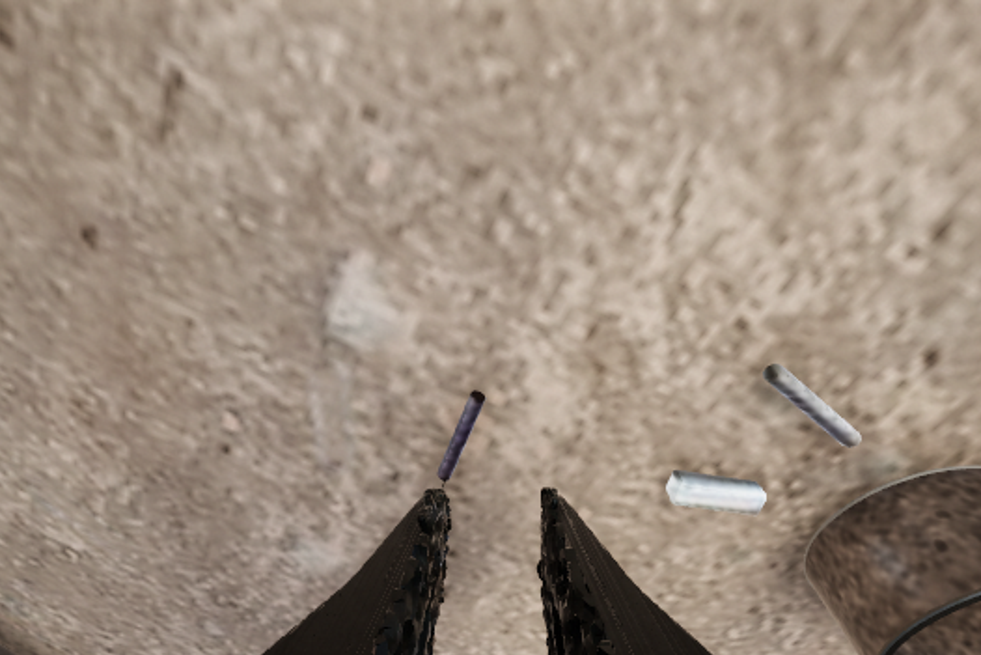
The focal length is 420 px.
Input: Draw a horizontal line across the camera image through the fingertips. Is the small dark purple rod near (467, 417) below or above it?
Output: In the camera image, the small dark purple rod near (467, 417) is above the fingertips.
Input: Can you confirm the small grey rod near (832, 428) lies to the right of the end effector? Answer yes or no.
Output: yes
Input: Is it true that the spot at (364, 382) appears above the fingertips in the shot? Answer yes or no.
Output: Yes.
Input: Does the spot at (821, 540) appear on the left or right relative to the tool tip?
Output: Right, as far as I can tell.
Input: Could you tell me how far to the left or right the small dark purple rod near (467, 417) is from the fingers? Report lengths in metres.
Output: About 0.007 m left, I think.
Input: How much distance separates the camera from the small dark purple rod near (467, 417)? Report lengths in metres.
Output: About 0.101 m from the camera.
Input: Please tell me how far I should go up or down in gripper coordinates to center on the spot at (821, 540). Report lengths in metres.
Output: Go 0.021 m down.
